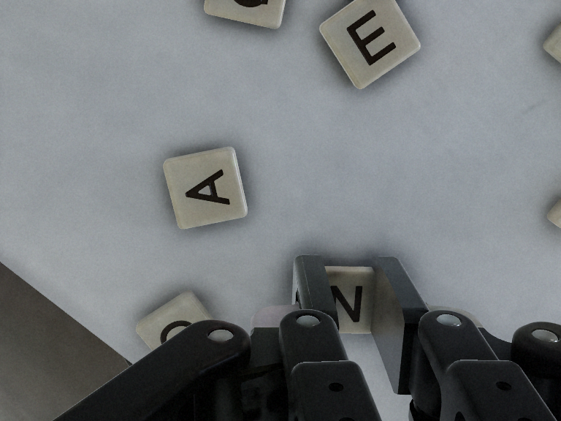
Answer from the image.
[request] For the log: distance between the spot at pixel (269,177) and the tile near (193,188)?
[reply] about 2.1cm
[request] I'm wondering how far the spot at pixel (33,348) is from the spot at pixel (4,319).
[reply] about 1.6cm
[request] The spot at pixel (4,319) is it farther from camera than the tile near (193,188)? (yes/no)
[reply] yes
